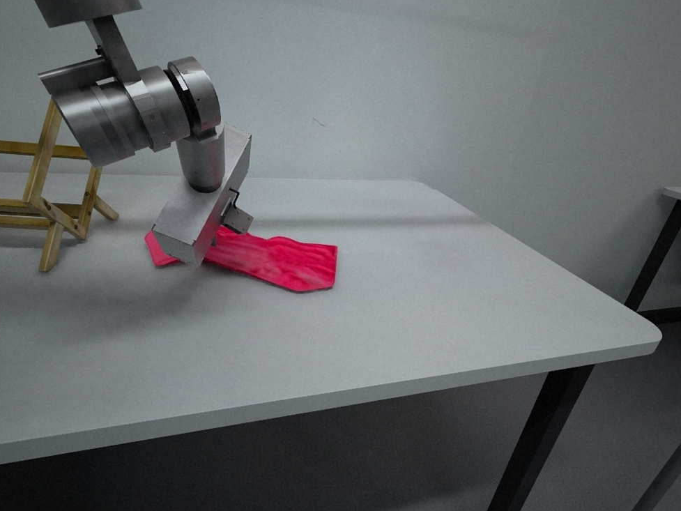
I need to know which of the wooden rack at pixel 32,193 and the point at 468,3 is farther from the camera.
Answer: the point at 468,3
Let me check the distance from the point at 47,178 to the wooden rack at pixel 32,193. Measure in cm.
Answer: roughly 49.2 centimeters
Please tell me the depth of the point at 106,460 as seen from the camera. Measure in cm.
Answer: roughly 105.5 centimeters
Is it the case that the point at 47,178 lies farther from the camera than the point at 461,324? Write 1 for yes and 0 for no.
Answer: 1
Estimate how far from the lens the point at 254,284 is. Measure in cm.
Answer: roughly 55.6 centimeters
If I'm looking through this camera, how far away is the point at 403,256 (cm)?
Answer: roughly 69.1 centimeters
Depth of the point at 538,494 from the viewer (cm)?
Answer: roughly 107.4 centimeters
